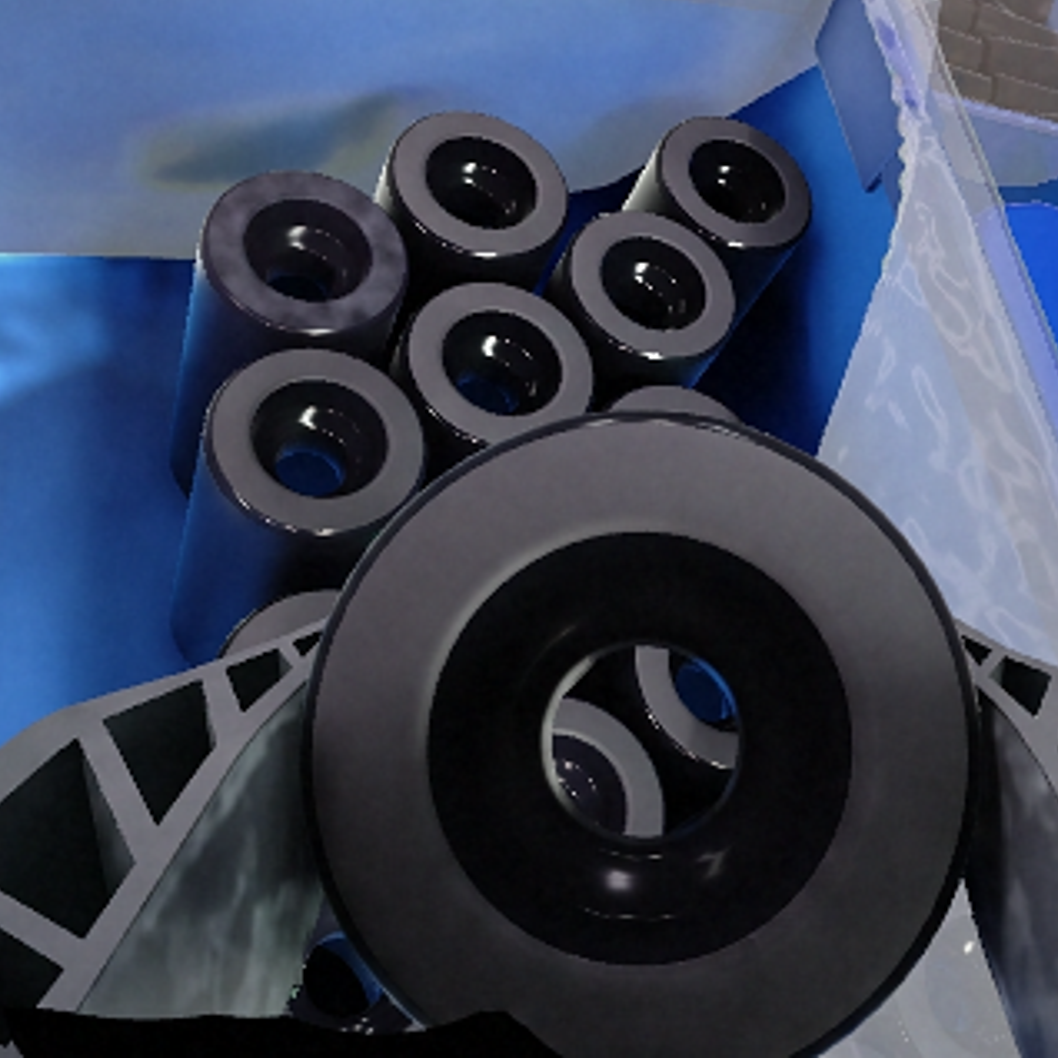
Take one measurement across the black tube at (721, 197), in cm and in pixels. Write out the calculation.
Physical size ≈ 5.1 cm
Edge pixels: (665, 136), (781, 262)
Size in pixels = √((781 - 665)² + (262 - 136)²) = 171 px
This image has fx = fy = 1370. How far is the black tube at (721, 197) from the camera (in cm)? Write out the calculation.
Depth = focal length · physical size / size in pixels = 1370 · 5.1 / 171 = 40.9 cm
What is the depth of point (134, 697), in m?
0.10
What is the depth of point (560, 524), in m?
0.10
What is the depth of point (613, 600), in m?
0.12
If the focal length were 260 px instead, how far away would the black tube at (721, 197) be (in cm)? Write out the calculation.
Depth = focal length · physical size / size in pixels = 260 · 5.1 / 171 = 7.8 cm
